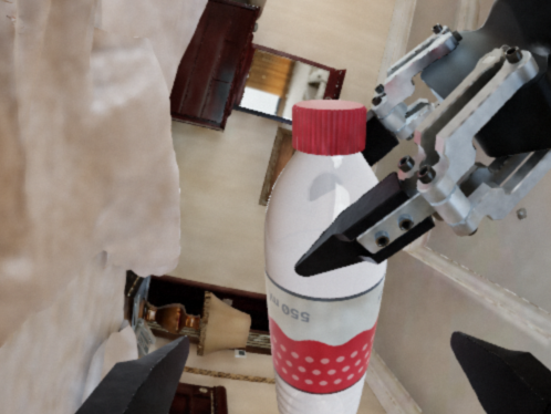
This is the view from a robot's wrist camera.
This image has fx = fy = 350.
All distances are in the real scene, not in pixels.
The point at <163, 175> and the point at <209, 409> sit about 161.2 cm from each other.
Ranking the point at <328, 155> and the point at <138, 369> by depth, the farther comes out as the point at <328, 155>.
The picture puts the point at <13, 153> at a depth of 14.2 cm.
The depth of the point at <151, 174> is 50.8 cm.
